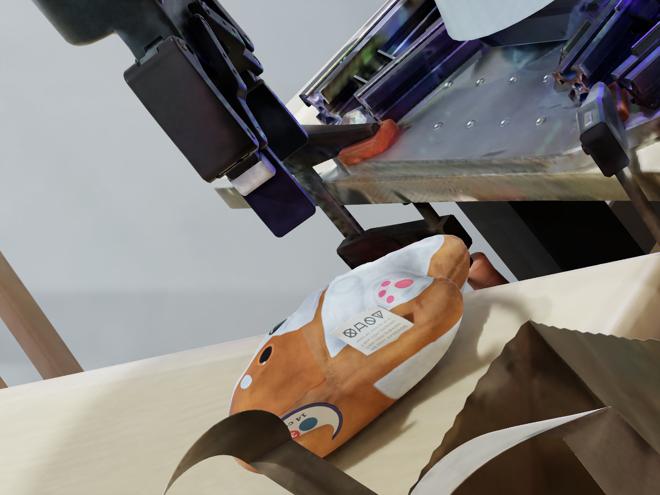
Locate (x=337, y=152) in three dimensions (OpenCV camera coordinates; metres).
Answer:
(0.005, -0.061, 1.511)

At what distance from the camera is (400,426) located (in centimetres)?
106.4

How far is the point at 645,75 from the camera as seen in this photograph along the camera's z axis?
4.068 feet

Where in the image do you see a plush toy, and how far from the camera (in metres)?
[361, 364], 1.047 metres

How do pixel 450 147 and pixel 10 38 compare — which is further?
pixel 10 38

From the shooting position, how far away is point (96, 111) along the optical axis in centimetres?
246.2

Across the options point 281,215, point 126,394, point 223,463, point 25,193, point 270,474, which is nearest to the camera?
point 270,474

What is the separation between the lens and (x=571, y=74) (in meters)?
1.312

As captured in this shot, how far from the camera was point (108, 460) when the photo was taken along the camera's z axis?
127.6 cm

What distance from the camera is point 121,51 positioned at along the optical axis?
249.5 cm

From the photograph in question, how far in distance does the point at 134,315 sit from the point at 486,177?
3.683 ft

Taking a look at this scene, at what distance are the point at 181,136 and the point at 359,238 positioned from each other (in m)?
0.600

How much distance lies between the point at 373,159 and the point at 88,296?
0.981 metres

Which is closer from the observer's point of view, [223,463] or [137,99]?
[223,463]

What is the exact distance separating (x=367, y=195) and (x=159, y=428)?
30.8cm

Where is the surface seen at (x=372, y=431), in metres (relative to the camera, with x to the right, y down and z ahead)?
(0.020, 0.085, 1.080)

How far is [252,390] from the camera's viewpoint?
3.489ft

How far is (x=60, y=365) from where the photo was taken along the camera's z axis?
176.7cm
